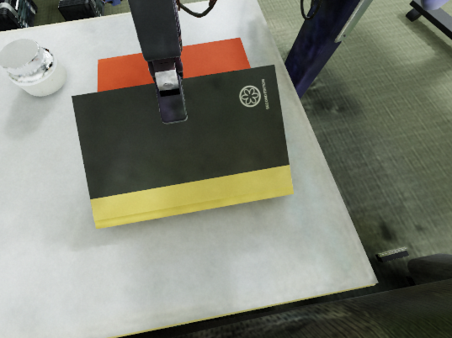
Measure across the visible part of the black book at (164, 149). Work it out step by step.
Physical span ≈ 24.0 cm
Edge pixels: (83, 162), (284, 130)
Apparent span = √((284 − 83)² + (162 − 130)²) = 204 px
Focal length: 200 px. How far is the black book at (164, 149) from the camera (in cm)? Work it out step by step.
Distance from the camera = focal length × physical span / apparent span = 200 × 24.0 / 204 = 23.5 cm
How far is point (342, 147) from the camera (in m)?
0.777
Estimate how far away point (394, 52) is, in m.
0.942
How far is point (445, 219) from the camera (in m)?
0.671
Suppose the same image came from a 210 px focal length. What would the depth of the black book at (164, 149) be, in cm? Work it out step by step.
Distance from the camera = focal length × physical span / apparent span = 210 × 24.0 / 204 = 24.7 cm
